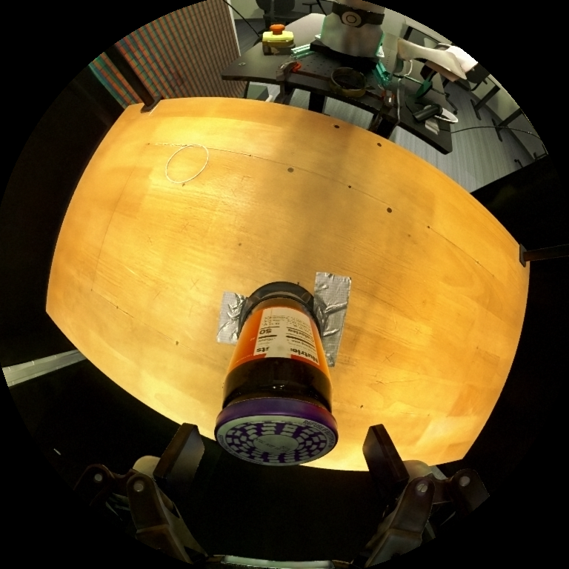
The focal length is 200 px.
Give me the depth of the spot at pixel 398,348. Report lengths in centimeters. roughly 25.8 cm
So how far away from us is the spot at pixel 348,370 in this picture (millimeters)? roughly 258 mm
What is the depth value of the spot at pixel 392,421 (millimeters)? roughly 255 mm
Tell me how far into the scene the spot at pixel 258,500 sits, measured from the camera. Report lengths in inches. roughly 11.3 in
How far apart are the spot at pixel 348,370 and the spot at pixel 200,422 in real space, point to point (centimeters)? roughly 24.8 cm
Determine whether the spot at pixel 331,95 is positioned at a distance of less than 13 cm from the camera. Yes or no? no
